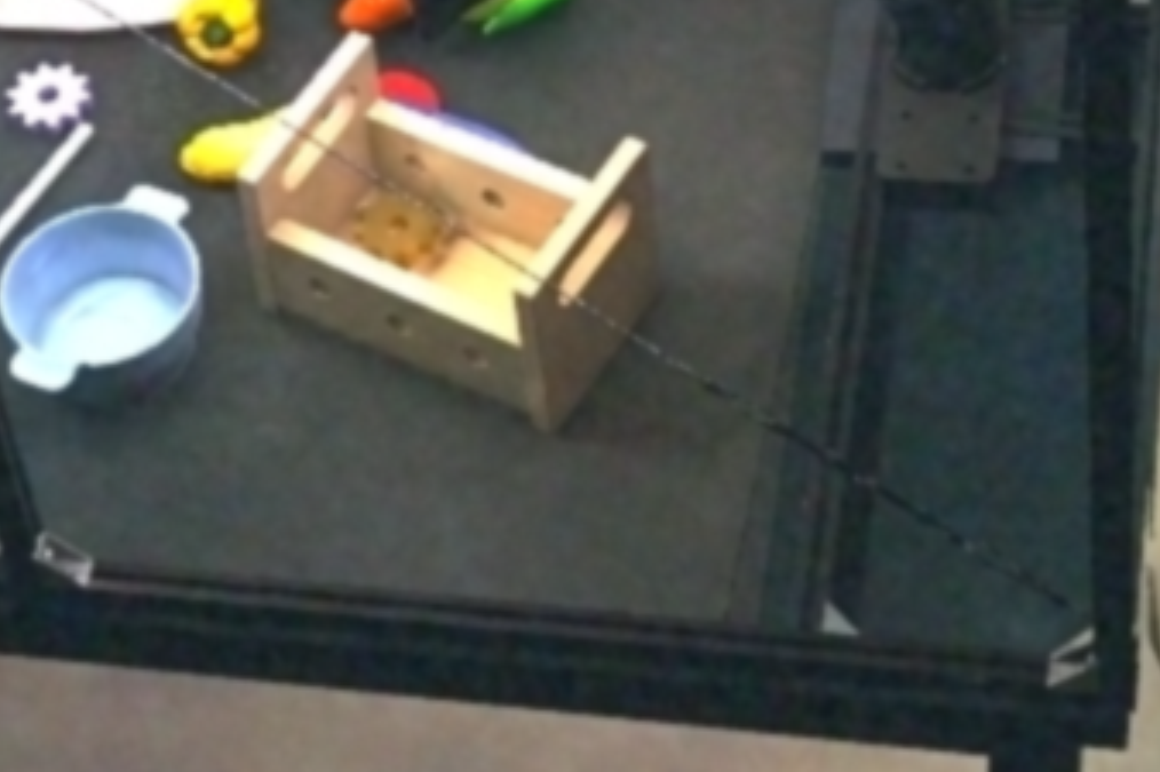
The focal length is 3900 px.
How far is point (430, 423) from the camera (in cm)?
225.0
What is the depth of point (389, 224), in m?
2.331
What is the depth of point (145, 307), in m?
2.327
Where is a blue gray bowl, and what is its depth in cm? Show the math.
Position in the image: (90, 317)
Opposite edges: (83, 209), (123, 407)
Span in the image = √((123 − 83)² + (407 − 209)²) = 202 px
Actual span ≈ 12.4 cm
Distance = focal length × actual span ÷ span in the image = 3900 × 12.4 ÷ 202 = 239.4 cm
